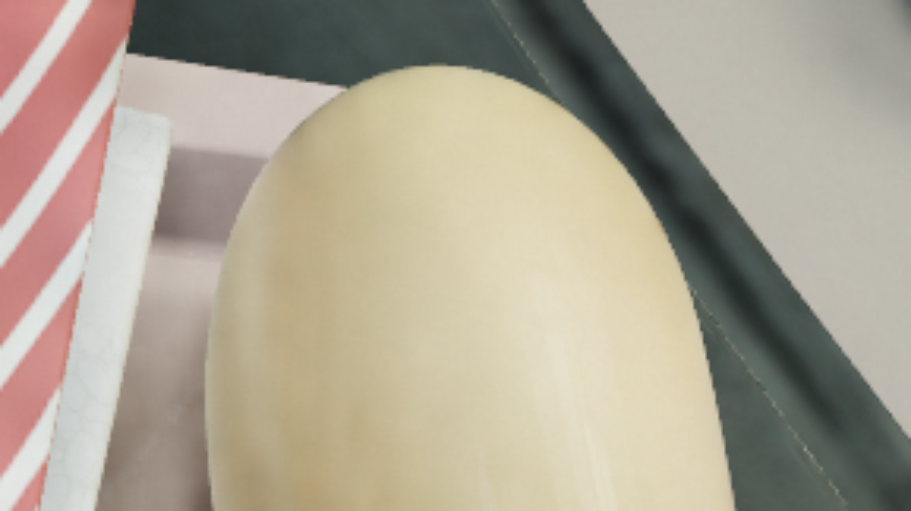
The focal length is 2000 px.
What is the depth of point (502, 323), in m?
0.144
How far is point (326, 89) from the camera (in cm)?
20.9
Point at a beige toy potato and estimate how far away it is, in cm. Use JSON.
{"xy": [408, 471], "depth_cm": 13.7}
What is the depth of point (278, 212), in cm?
16.1
